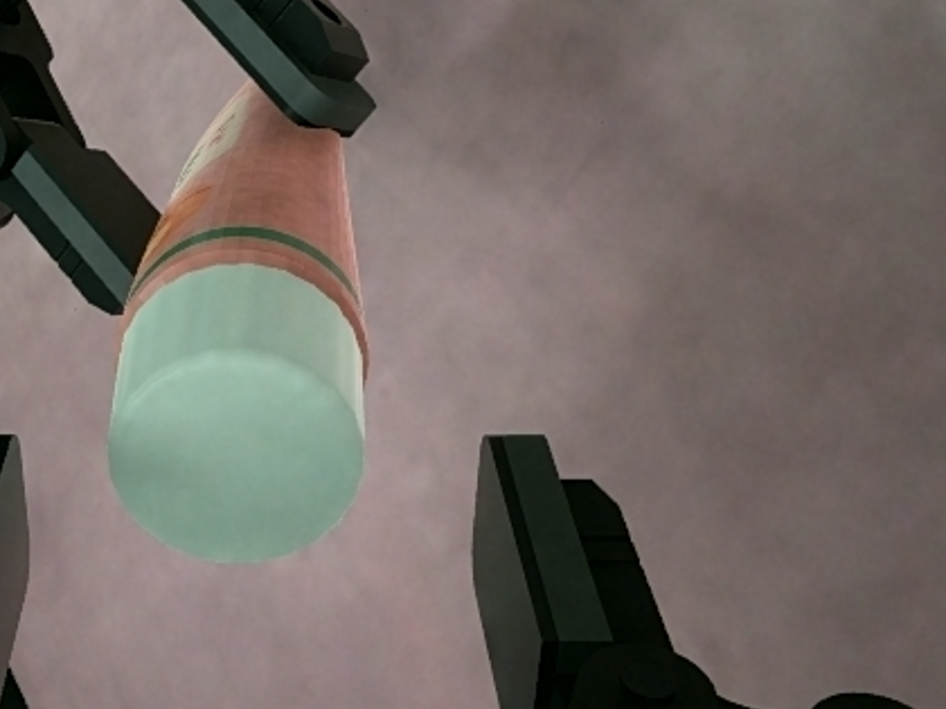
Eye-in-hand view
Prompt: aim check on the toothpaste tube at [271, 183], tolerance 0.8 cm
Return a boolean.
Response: false

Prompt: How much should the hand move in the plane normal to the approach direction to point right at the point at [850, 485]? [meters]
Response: 0.129 m right / 0.081 m down

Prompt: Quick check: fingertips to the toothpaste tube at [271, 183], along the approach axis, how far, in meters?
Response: 0.053 m

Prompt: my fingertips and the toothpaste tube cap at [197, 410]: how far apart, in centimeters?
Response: 1.3 cm

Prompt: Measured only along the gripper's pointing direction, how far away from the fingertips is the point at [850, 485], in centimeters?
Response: 11.8 cm

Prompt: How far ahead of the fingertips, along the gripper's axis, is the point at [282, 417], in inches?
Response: 0.3 in

